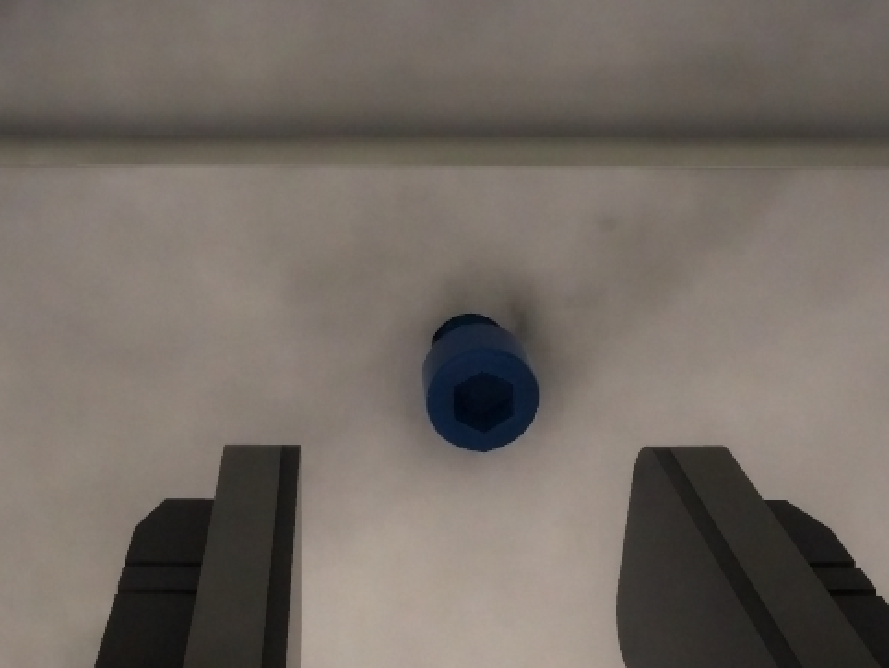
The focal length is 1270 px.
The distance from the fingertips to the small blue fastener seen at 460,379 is 1.2 inches.
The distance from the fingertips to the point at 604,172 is 2.1 inches.
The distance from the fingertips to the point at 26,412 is 2.6 inches.
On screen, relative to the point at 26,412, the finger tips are lower.
